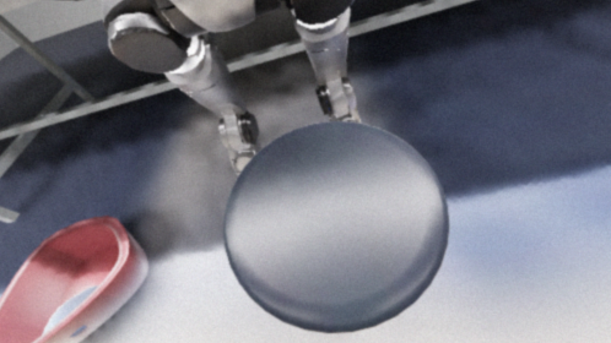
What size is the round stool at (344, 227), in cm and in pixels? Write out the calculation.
Actual size: about 31.5 cm
Edges: (223, 227), (450, 227)
Size in pixels = 450 - 223 = 227 px
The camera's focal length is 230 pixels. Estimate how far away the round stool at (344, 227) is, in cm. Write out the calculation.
Depth = focal length * actual size / size in pixels = 230 * 31.5 / 227 = 31.9 cm
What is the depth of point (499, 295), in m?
0.55
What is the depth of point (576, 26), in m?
1.03
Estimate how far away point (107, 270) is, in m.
0.84
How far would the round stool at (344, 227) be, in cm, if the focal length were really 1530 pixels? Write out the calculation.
Depth = focal length * actual size / size in pixels = 1530 * 31.5 / 227 = 212.3 cm
